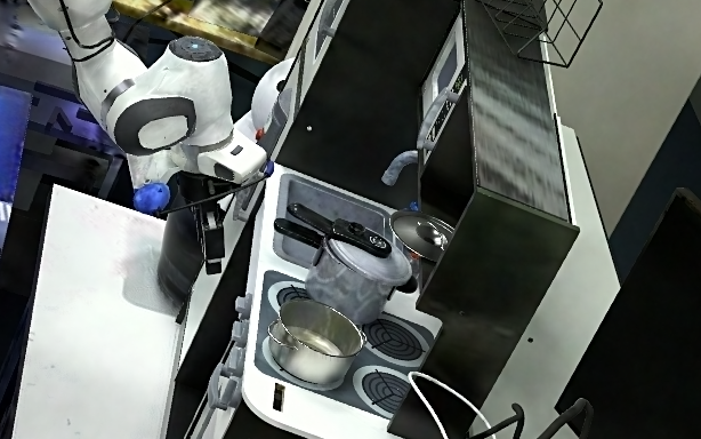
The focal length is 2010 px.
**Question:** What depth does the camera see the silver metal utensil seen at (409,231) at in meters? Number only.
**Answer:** 2.60

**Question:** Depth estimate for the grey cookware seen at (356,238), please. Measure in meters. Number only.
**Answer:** 2.76

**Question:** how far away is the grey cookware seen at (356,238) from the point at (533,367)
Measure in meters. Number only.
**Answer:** 0.40

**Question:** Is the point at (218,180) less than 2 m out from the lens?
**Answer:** No

